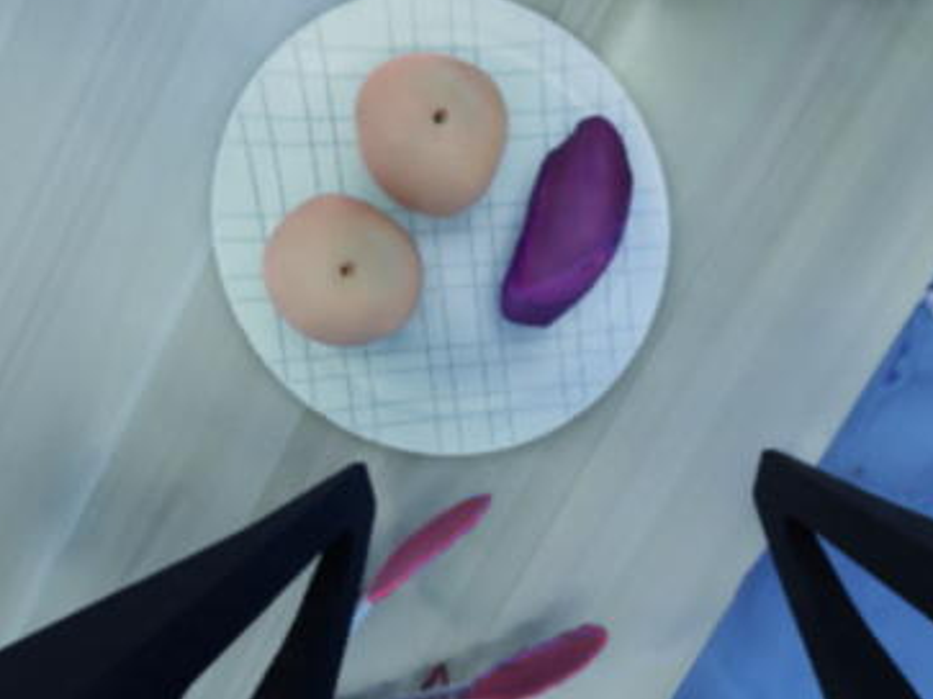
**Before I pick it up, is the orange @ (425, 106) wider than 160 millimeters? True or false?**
false

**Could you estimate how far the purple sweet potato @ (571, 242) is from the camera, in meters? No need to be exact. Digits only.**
0.25

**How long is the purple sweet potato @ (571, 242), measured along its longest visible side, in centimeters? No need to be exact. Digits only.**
11

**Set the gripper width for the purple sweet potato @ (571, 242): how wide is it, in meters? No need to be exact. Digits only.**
0.05

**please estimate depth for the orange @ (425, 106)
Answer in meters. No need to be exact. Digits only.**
0.22

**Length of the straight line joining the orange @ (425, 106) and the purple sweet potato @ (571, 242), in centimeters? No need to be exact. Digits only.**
9

